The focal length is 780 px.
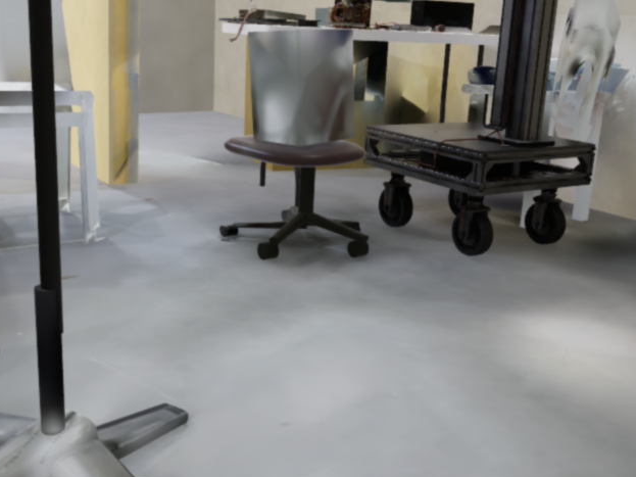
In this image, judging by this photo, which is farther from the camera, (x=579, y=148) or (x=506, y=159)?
(x=579, y=148)

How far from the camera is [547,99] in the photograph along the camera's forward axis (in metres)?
2.843

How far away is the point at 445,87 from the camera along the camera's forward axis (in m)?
3.635

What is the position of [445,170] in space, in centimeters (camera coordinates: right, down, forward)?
(41.9, -22.5, 256.7)

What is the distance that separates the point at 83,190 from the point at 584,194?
190.5cm

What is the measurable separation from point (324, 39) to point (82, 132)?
0.809 metres

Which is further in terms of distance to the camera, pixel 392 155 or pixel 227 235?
pixel 392 155

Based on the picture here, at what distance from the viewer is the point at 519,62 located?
2.456m

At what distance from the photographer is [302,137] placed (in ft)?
7.605

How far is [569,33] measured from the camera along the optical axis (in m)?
2.715

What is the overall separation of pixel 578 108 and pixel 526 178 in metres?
0.599

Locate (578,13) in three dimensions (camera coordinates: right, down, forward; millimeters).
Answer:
(895, -773, 2692)

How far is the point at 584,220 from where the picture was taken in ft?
10.273

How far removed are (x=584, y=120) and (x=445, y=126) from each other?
1.696 ft

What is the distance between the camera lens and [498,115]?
2.510 m

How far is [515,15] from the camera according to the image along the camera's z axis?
237.9cm

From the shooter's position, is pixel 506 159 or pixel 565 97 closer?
pixel 506 159
